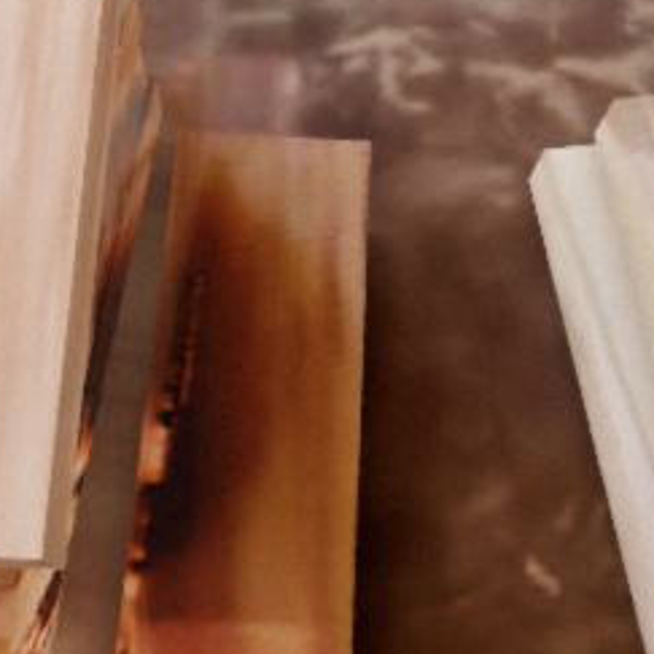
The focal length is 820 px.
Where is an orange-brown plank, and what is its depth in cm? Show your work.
Pixel: (254, 539)
Endpoints: (145, 408), (360, 423)
Size in pixels = √((360 − 145)² + (423 − 408)²) = 216 px
Physical size ≈ 7.2 cm
Depth = focal length × physical size / size in pixels = 820 × 7.2 / 216 = 27.3 cm
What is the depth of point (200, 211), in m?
0.30
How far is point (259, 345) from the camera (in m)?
0.28
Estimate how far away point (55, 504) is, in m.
0.17
